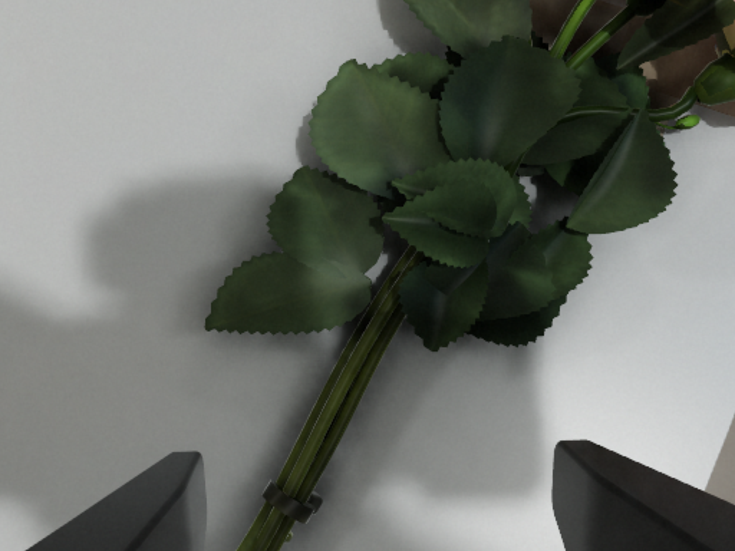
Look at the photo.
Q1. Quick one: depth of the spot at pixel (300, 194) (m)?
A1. About 0.28 metres from the camera.

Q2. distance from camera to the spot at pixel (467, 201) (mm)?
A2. The depth is 244 millimetres.

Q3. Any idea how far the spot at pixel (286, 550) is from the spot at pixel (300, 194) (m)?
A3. roughly 0.12 metres

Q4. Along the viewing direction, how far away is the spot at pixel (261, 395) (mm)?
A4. Its depth is about 289 millimetres.

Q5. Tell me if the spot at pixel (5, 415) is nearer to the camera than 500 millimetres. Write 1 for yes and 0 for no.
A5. 1

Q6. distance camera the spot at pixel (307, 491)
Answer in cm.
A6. Its depth is about 27 centimetres.

